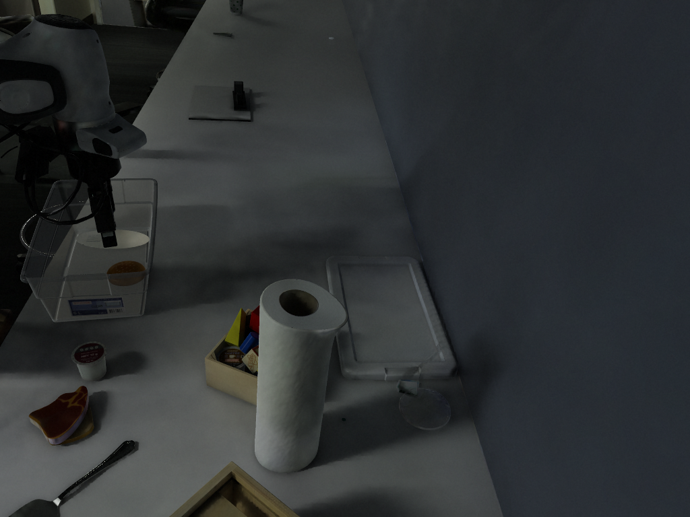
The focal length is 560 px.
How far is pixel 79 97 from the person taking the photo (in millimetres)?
772

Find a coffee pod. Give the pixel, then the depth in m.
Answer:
(91,367), 0.846 m

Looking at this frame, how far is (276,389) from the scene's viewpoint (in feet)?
2.198

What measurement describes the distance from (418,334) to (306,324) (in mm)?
436

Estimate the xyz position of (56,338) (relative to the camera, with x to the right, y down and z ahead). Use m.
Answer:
(-0.482, 0.134, 0.931)

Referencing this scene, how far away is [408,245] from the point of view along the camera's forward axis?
49.81 inches

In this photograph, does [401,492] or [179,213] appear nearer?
[401,492]

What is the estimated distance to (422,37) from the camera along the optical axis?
130.8 cm

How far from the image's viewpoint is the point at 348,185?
1467 millimetres

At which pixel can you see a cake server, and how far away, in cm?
[36,509], 69.2 cm

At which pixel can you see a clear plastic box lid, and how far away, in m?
(379, 345), 0.976 m

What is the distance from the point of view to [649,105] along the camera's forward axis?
48.3 cm

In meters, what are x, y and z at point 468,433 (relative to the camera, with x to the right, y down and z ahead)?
(0.191, 0.269, 0.859)

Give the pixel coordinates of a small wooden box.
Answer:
(237, 379)

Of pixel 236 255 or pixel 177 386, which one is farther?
pixel 236 255

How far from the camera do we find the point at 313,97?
1.965 meters

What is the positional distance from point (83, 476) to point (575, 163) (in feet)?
2.362

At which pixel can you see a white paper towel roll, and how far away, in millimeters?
(286, 392), 669 millimeters

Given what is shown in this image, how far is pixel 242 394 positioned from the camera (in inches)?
33.78

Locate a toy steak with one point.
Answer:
(60, 415)

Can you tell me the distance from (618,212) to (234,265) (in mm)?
787

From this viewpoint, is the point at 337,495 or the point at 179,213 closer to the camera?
the point at 337,495

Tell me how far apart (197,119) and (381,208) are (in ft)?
2.295
